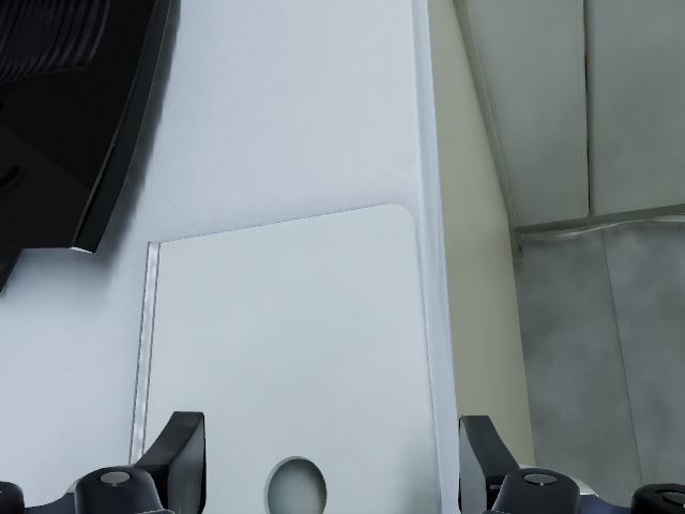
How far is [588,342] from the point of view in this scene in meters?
1.058

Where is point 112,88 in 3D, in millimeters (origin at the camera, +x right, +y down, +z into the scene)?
(-84, -62, 264)

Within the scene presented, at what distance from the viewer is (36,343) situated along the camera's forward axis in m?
0.285

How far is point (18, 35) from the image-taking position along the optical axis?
29.5 cm

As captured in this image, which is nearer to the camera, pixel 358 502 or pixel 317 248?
pixel 358 502

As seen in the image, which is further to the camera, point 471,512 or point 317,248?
point 317,248

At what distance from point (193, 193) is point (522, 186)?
715 mm

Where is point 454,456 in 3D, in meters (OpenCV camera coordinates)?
(0.039, 0.069, 0.250)

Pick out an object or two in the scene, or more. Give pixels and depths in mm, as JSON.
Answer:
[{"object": "thin rectangular plate", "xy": [140, 392], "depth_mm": 232}]

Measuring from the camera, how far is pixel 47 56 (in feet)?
0.932

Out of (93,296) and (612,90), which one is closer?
(93,296)

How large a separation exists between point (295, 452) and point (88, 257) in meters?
0.136

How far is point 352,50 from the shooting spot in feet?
0.961

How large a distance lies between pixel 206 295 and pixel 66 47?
0.397 feet

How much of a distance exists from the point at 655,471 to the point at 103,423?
2.937 ft

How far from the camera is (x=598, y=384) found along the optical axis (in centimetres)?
103.0

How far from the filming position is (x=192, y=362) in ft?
0.755

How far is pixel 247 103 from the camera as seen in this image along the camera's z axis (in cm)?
30.0
